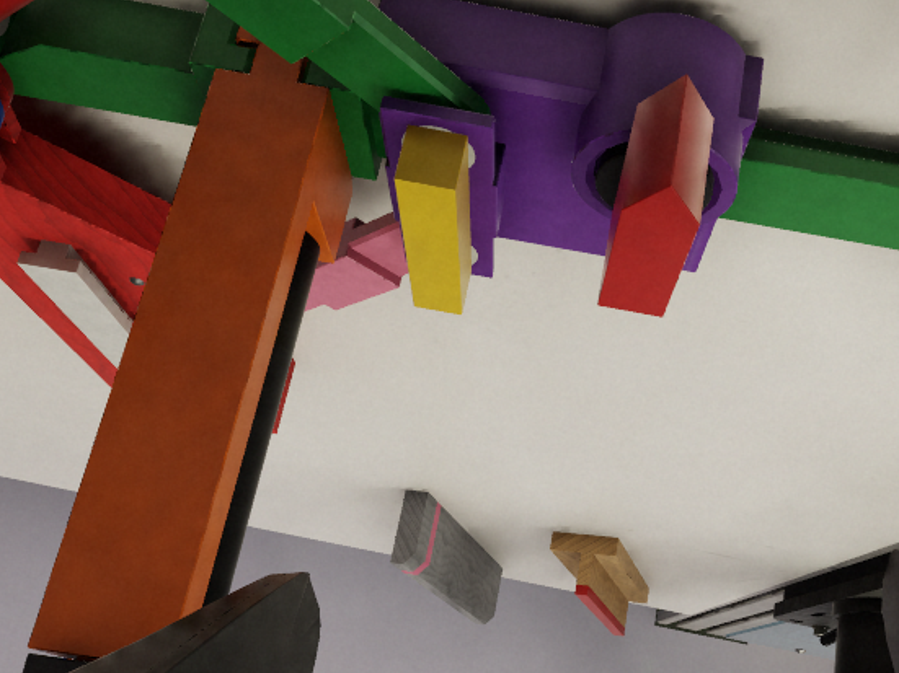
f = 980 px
The actual distance between the grey plank @ (469, 587) and the orange rectangular post @ (123, 522) is close to 49 centimetres.
The orange rectangular post @ (123, 522) lies at roughly 17 centimetres from the camera.
The real width of the red pointed block is roughly 2 centimetres.
The grey plank has a depth from the camera of 66 centimetres.
